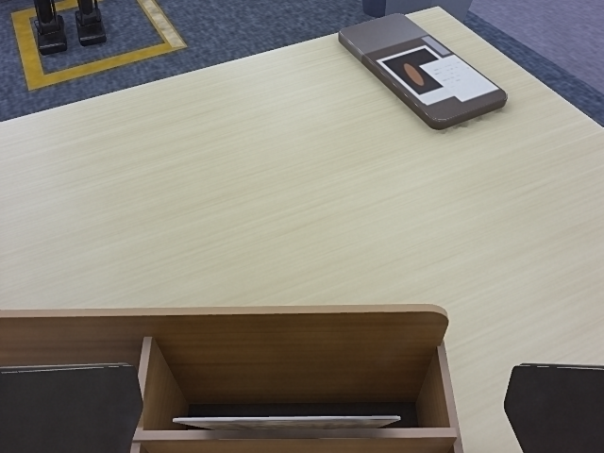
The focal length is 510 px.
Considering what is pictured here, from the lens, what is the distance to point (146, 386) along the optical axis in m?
0.16

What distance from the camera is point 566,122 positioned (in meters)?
0.40

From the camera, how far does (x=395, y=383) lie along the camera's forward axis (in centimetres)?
19.1

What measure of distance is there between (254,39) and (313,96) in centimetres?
161.8

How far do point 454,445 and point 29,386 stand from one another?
125mm

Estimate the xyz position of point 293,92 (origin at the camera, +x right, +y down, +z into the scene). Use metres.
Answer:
(-0.007, -0.113, 0.432)

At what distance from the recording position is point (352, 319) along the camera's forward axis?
15.5 cm

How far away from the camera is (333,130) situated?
398 mm

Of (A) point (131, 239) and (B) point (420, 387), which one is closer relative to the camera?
(B) point (420, 387)

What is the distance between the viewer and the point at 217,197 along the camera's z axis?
0.35 metres

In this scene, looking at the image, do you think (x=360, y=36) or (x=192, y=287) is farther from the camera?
(x=360, y=36)

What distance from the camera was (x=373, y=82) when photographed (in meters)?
0.44

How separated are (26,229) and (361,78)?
0.943 ft

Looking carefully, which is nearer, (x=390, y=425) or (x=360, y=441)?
(x=360, y=441)

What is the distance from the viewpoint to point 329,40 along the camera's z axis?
486mm

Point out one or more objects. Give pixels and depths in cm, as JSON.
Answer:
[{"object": "grey-brown smartphone", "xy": [432, 86], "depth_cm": 41.5}]

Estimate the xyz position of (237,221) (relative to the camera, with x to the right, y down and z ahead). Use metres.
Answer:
(-0.043, -0.003, 0.340)

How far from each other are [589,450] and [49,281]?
308 millimetres
